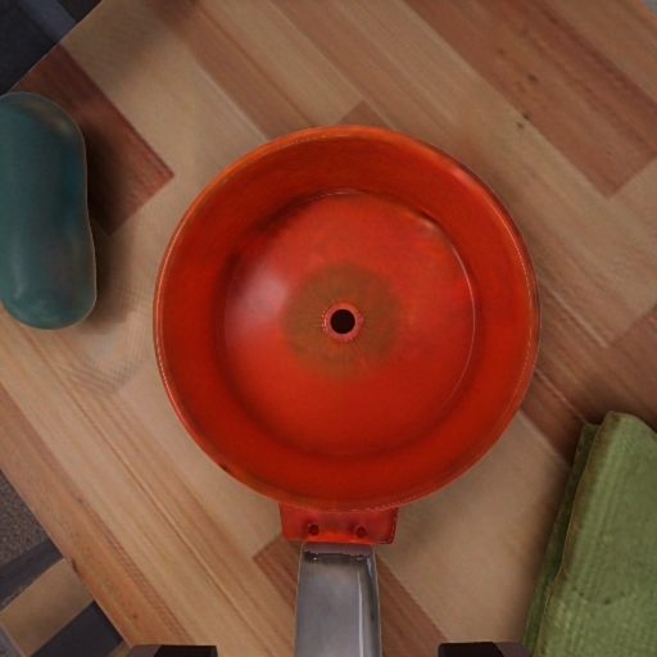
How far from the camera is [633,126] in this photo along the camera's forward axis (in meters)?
0.108

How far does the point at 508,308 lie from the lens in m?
0.090

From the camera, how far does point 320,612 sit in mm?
80

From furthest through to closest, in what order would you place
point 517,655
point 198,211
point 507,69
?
point 507,69 → point 198,211 → point 517,655

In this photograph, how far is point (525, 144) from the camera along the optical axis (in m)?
0.110

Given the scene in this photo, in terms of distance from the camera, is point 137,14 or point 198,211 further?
point 137,14

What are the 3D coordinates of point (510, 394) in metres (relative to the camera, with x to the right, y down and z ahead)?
(0.040, 0.014, 0.081)

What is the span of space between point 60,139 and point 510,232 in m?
0.124

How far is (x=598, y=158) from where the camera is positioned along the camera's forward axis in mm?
108

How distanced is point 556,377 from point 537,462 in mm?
25

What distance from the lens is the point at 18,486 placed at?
0.395ft

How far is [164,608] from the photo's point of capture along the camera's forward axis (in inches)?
4.47

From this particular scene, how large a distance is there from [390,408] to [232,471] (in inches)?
1.83

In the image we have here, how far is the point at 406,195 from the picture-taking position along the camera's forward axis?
10.6cm

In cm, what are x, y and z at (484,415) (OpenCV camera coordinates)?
(3.6, 2.0, 8.7)

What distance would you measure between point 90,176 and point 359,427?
120 millimetres

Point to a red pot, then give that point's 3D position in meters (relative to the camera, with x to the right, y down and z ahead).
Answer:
(293, 345), at (-0.011, 0.005, 0.111)

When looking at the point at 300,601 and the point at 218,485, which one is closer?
the point at 300,601
